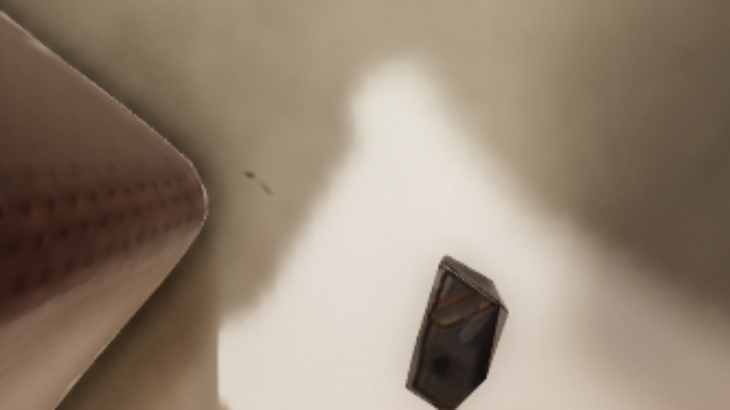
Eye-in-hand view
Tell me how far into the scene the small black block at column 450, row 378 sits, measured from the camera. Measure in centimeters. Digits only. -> 15.2
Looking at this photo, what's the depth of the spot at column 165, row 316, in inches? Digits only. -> 7.4
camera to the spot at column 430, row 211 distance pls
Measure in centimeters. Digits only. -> 15.6
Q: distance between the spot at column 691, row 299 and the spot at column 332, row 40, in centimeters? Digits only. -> 13.2
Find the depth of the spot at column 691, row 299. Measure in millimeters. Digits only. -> 137
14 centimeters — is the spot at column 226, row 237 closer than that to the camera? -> No
